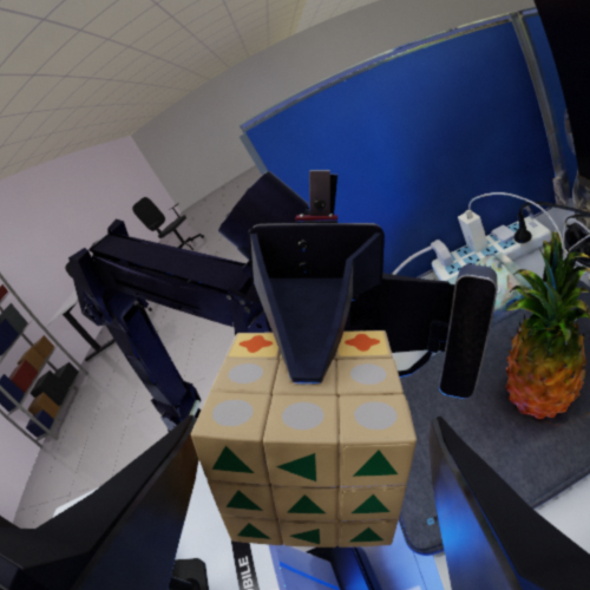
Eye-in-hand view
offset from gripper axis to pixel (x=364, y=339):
right: 0.017 meters, up: 0.015 meters
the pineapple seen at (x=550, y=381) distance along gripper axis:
0.179 meters
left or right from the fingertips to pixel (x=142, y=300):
left
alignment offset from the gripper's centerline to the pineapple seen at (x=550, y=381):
right: 0.232 meters, down: 0.138 meters
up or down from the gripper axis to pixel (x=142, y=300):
down
